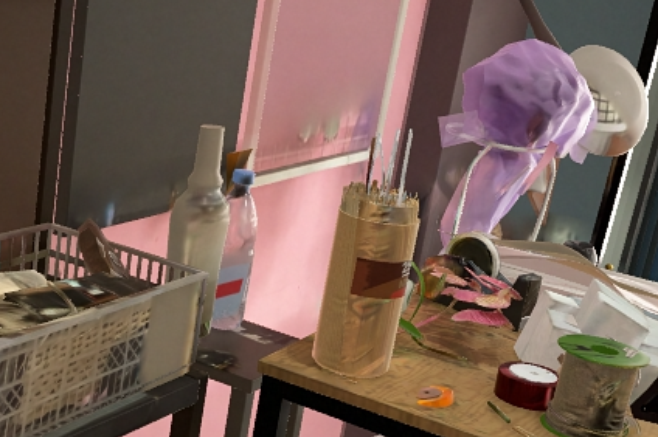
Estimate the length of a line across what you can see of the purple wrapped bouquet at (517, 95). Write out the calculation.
Actual size ~ 24.6 cm
Edge pixels: (464, 89), (594, 105)
Size in the image = sqrt((594 - 464)**2 + (105 - 89)**2) = 131 px
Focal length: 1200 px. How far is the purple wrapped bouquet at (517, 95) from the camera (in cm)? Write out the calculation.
Distance = focal length * actual size / size in the image = 1200 * 24.6 / 131 = 225.3 cm
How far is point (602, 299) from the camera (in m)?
1.525
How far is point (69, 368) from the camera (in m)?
1.384
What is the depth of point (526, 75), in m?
2.181
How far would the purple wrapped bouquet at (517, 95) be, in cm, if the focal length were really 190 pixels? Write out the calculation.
Distance = focal length * actual size / size in the image = 190 * 24.6 / 131 = 35.7 cm
